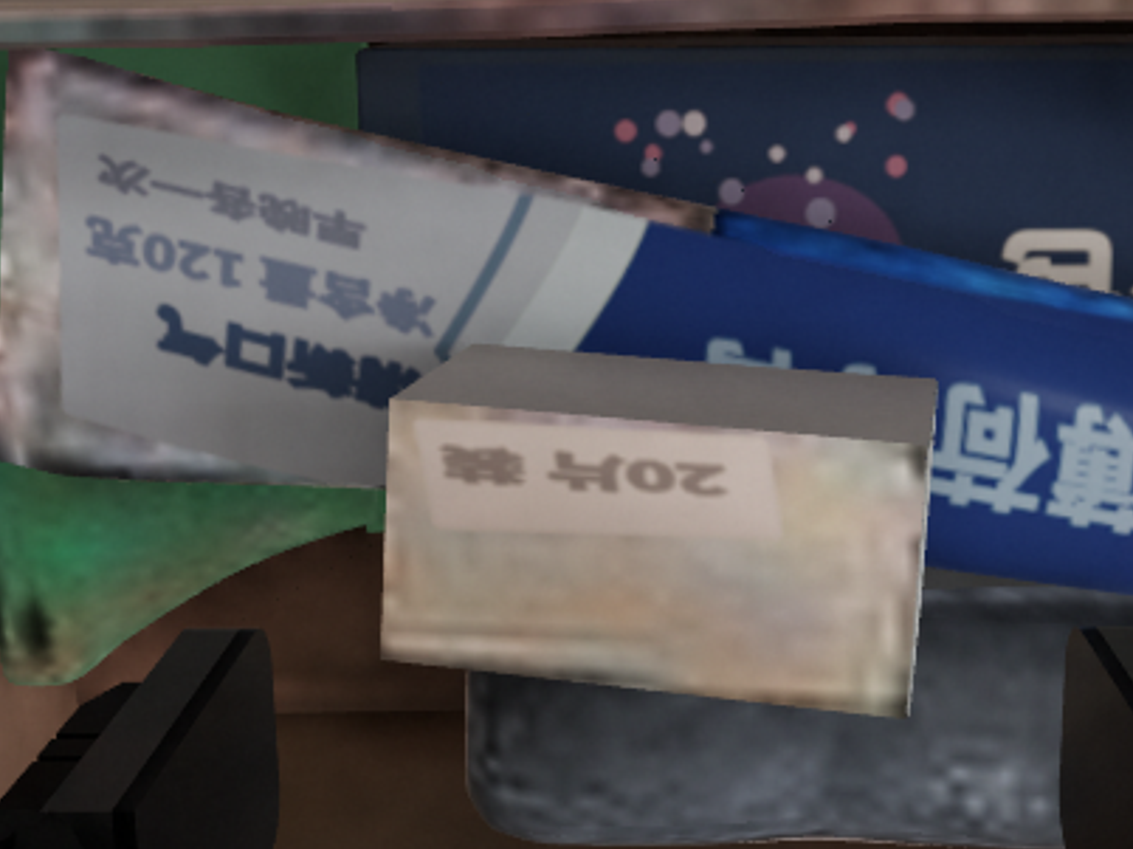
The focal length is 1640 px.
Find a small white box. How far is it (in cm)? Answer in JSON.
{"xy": [607, 545], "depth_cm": 18.5}
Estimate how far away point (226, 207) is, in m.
0.223
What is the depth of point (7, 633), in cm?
25.5
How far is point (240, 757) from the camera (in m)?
0.141
